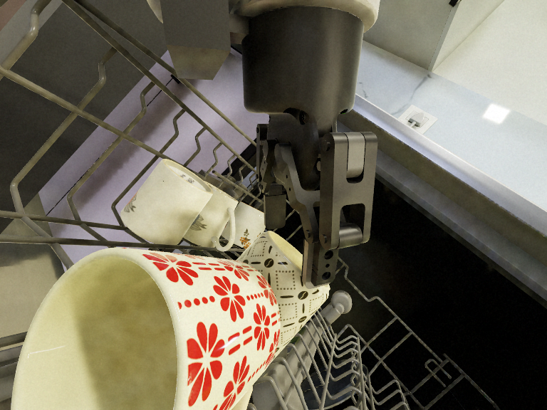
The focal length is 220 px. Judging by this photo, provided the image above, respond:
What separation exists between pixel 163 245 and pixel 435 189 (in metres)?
0.393

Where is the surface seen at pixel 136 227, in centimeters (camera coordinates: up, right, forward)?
(-2.0, -12.1, 19.7)

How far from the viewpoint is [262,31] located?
116mm

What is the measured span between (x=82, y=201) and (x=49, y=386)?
28.54 inches

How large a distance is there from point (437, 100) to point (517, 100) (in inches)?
9.90

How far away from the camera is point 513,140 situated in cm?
79.3

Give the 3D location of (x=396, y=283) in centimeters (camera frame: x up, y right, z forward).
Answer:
(-27.3, 42.6, 77.5)

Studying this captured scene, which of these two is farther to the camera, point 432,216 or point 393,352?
point 393,352

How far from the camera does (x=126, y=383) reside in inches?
4.49

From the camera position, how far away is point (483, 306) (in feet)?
1.696

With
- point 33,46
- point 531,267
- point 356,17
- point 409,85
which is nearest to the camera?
point 356,17

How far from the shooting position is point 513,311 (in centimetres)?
40.5

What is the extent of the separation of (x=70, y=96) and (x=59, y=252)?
43.9 centimetres

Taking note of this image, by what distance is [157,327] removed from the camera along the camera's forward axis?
5.65 inches

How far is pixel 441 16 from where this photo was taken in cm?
76.3

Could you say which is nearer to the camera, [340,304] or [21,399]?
[21,399]

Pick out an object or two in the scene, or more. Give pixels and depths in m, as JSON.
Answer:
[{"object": "wall socket", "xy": [409, 110], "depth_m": 0.928}]

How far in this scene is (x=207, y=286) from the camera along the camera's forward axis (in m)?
0.090
